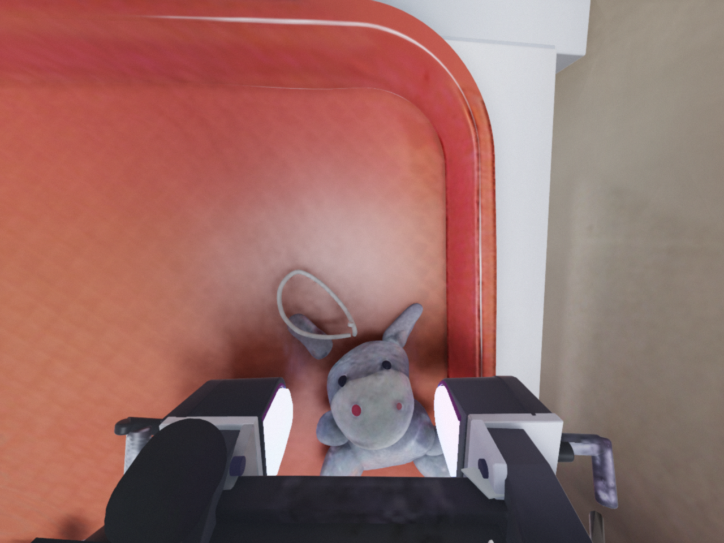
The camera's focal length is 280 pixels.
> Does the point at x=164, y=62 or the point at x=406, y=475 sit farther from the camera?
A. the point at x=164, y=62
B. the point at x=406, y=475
B
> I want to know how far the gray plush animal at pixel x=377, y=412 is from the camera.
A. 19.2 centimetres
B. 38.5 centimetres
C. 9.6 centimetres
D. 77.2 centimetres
C
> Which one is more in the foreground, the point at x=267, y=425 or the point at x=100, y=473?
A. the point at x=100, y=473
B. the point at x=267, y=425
B
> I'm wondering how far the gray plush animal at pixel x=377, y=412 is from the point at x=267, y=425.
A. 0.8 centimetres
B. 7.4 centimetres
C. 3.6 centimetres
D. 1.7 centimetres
C
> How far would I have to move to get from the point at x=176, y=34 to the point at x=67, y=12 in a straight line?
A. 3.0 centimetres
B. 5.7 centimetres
A
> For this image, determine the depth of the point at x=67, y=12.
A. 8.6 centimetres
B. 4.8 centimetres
A
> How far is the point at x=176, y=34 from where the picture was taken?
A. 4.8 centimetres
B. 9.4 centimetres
B
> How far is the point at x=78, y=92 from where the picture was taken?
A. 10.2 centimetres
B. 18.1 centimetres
A
